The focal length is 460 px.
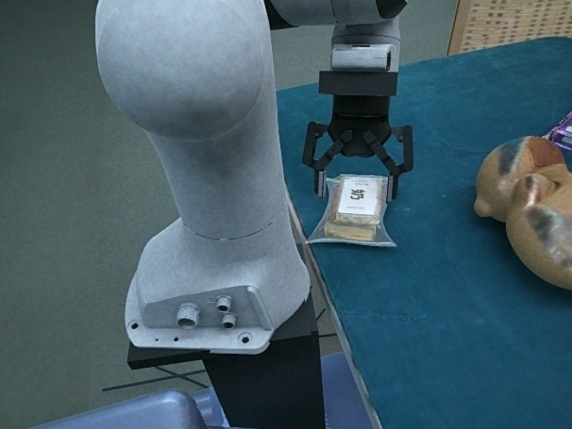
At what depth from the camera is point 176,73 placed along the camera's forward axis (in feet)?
0.808

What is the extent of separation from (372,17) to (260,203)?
244 millimetres

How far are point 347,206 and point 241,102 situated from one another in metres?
0.364

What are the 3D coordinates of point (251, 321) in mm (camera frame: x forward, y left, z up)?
(507, 38, -117)

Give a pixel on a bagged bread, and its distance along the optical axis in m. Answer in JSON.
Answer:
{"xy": [351, 211], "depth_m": 0.610}

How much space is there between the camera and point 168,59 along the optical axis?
9.56 inches

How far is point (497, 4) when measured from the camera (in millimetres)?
1159

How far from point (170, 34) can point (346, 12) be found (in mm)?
311

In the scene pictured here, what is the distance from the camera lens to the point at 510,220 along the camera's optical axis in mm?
543

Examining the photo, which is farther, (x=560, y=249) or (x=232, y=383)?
(x=232, y=383)

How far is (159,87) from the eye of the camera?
0.823 feet

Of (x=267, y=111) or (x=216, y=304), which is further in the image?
(x=216, y=304)

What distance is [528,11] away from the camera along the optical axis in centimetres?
115.3

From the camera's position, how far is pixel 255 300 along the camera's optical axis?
474 millimetres

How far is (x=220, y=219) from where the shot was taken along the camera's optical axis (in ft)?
1.377

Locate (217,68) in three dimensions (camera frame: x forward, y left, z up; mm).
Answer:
(251, 37, 79)

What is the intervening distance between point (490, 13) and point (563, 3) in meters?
0.164

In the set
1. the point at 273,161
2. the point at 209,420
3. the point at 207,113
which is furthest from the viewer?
the point at 209,420
